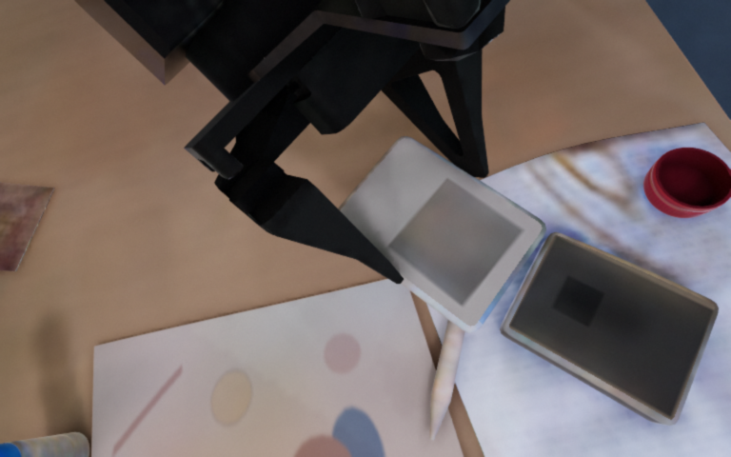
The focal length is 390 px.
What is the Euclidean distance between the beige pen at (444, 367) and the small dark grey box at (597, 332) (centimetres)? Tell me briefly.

approx 8.4 cm

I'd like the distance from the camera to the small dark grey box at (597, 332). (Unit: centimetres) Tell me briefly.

Looks like 21.0 cm.

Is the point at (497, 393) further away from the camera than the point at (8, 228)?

No

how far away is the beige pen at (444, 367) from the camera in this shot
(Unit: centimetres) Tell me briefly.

Looks like 22.3 cm.

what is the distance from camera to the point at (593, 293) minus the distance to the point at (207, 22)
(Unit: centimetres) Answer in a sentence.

My estimate is 10.4 cm.

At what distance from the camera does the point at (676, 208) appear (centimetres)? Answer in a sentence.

The camera is 23.3 cm from the point at (676, 208).

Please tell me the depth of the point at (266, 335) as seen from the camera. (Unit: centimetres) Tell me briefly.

Maybe 25.6 cm.

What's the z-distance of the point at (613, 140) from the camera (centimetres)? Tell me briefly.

Roughly 26.8 cm from the viewpoint.

